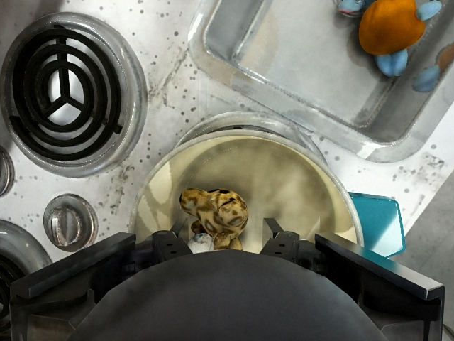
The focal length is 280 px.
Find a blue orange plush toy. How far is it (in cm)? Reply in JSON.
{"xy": [391, 24], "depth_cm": 21.3}
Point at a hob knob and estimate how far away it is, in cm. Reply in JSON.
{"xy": [64, 229], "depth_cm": 24.4}
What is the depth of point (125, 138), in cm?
22.6
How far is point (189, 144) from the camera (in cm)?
14.5
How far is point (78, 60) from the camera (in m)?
0.230
